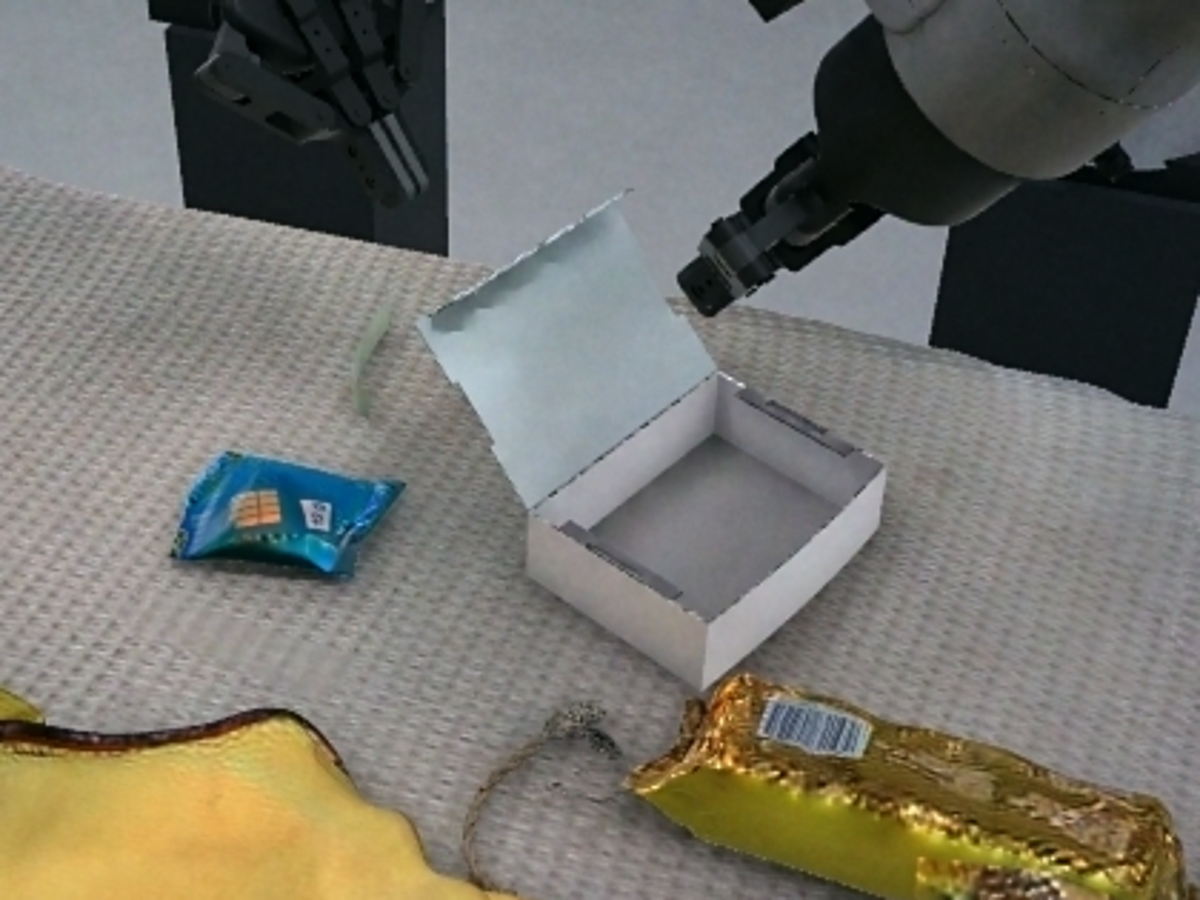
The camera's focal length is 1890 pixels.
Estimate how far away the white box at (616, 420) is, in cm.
79.6
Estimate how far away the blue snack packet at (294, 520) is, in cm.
87.4
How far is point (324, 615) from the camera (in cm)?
80.1
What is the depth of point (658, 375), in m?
0.85
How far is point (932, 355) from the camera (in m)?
0.93
